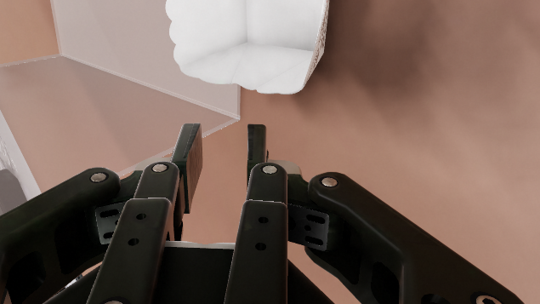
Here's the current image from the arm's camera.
How far ahead of your fingertips is the point at x=228, y=4, counting only the way the gripper faces (cm)? Leave out the unit. Answer: 4.5
